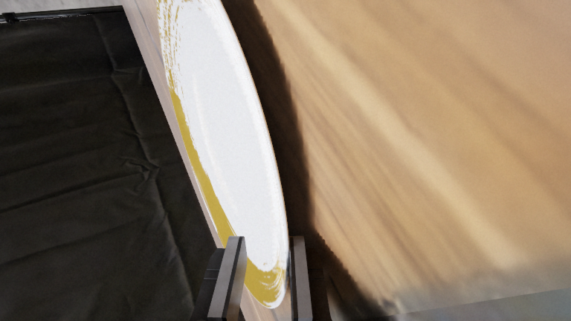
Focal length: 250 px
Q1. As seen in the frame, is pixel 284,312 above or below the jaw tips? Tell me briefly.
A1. In the frame, pixel 284,312 is below the jaw tips.

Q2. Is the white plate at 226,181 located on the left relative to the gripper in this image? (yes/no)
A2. yes

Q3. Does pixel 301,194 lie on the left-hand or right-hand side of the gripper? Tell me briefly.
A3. From what I can see, right.

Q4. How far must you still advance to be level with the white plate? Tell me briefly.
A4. 4.8 inches in the pointing direction.

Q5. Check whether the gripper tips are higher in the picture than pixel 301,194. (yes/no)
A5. No.

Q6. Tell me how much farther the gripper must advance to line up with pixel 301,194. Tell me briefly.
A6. Approximately 0.8 inches.

